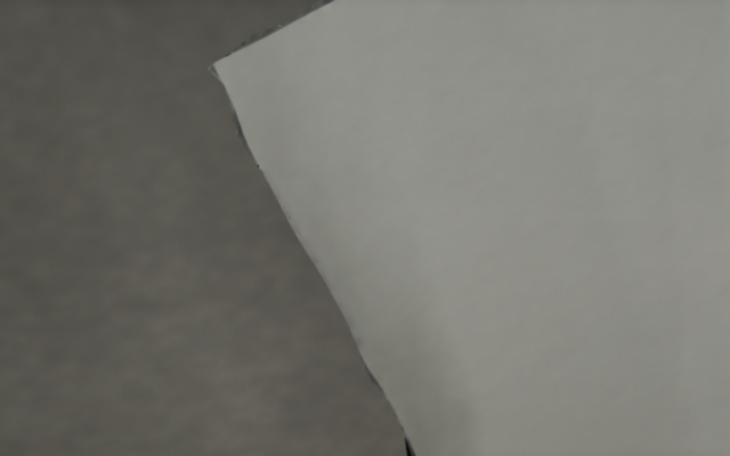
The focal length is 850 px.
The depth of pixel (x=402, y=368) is 0.09 m.
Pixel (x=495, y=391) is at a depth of 0.09 m.
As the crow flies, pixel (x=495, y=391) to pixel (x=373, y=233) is 0.02 m.
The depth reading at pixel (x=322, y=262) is 0.08 m.
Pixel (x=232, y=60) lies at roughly 0.08 m from the camera.
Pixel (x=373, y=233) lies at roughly 0.08 m from the camera.
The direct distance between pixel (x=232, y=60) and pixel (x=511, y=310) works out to 0.04 m.
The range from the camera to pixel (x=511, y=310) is 0.08 m.
